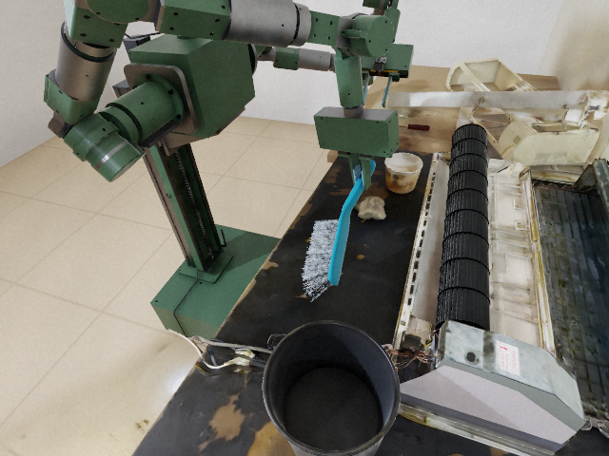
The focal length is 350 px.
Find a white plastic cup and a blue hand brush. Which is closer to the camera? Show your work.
White plastic cup: pixel (399, 166), depth ≈ 110.5 cm
Blue hand brush: pixel (336, 238), depth ≈ 65.2 cm
Comparison: 65.2 < 110.5
Closer: blue hand brush
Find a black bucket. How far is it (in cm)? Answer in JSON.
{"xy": [341, 380], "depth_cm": 59.4}
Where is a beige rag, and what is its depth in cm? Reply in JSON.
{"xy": [370, 206], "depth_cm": 98.4}
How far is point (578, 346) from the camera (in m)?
0.65
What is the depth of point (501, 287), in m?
0.78
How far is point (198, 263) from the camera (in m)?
1.45
